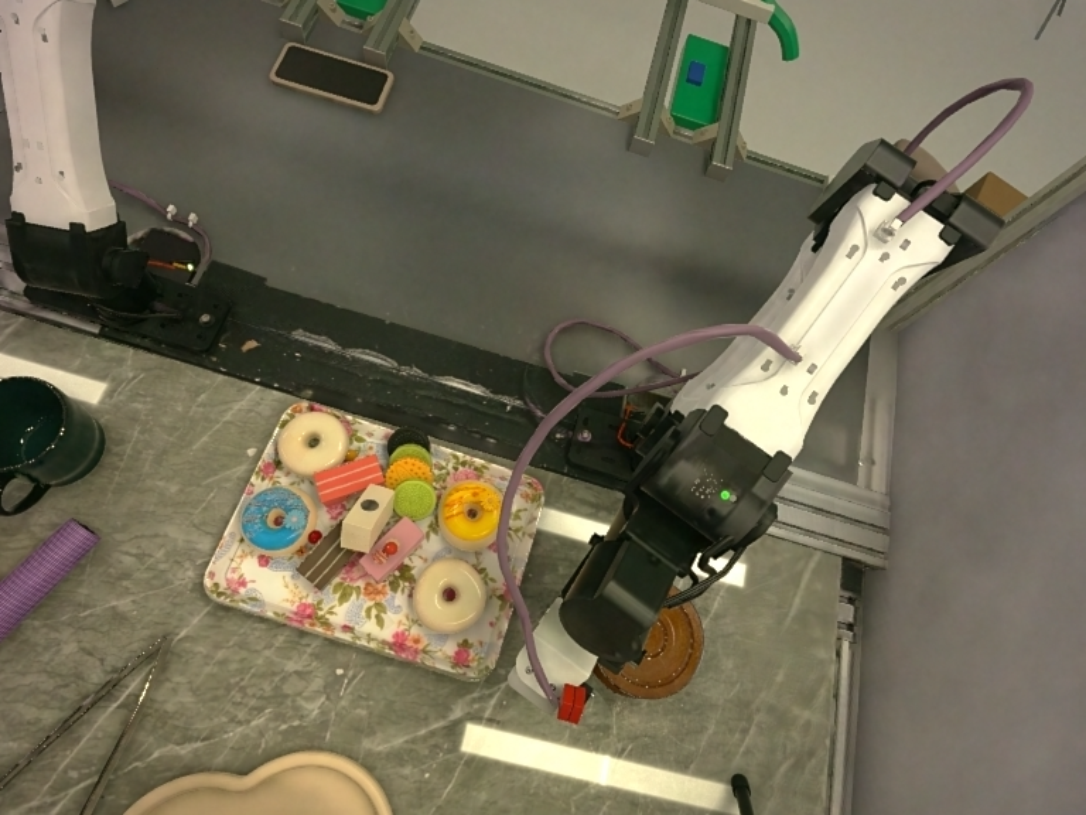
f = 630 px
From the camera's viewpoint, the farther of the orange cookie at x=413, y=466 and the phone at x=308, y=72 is the phone.
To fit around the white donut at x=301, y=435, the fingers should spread 7.0 centimeters.
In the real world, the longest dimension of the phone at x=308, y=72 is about 15.2 centimeters.
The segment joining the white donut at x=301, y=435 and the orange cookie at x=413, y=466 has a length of 12.0 centimeters.
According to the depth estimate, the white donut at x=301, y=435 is 66.0 centimeters from the camera.
